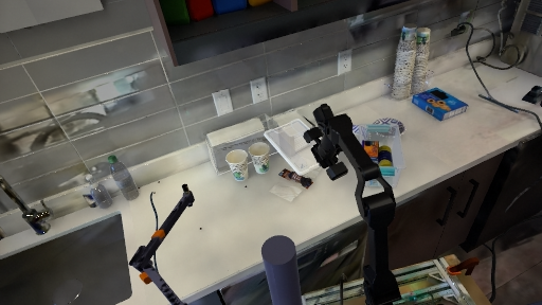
the blue cardboard box at (435, 103) real width: 0.21m
the blue cardboard box at (435, 103)-the clear bottle at (127, 182) closer to camera: The clear bottle
Euclidean the paper cup at (258, 153)–the blue cardboard box at (435, 103): 0.89m
the paper cup at (258, 153) depth from viewpoint: 1.45m
the soap bottle at (103, 201) camera range: 1.35m
